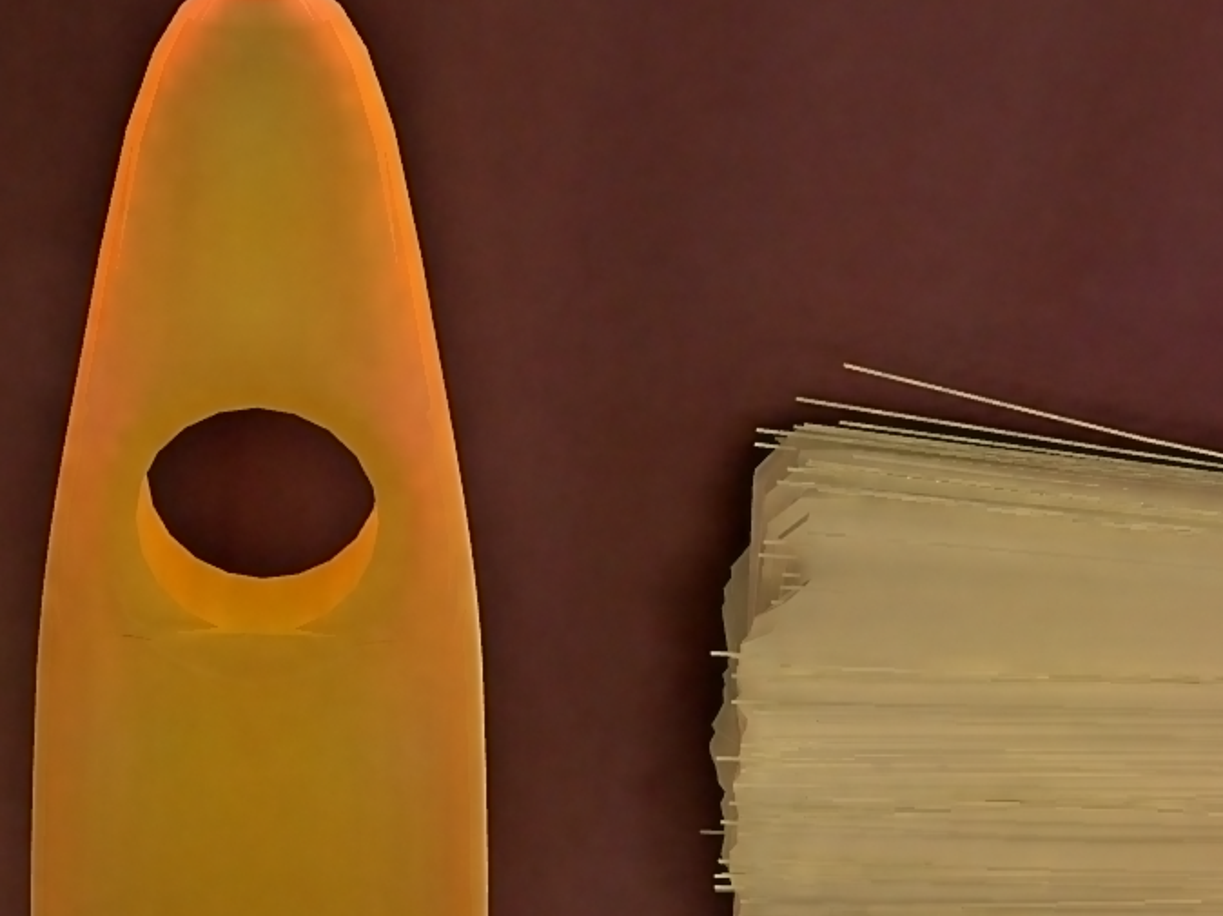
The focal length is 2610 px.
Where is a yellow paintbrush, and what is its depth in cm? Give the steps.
Position in the image: (309, 775)
Edge pixels: (47, 553), (471, 553)
Size in the image = 471 - 47 = 424 px
True size ≈ 1.4 cm
Depth = focal length · true size / size in the image = 2610 · 1.4 / 424 = 8.6 cm
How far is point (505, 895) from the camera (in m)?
0.122
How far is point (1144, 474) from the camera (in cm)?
10.9
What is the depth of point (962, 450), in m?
0.110
